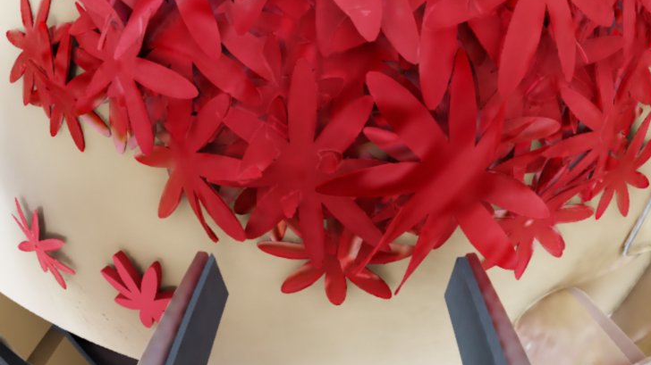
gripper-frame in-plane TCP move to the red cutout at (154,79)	0.054 metres left / 0.065 metres up
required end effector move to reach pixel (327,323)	0.005 metres left / 0.059 metres down / 0.019 metres forward
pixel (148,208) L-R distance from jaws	0.083 metres left
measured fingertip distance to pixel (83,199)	0.131 metres
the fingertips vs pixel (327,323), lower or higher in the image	higher
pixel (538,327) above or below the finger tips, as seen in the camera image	below
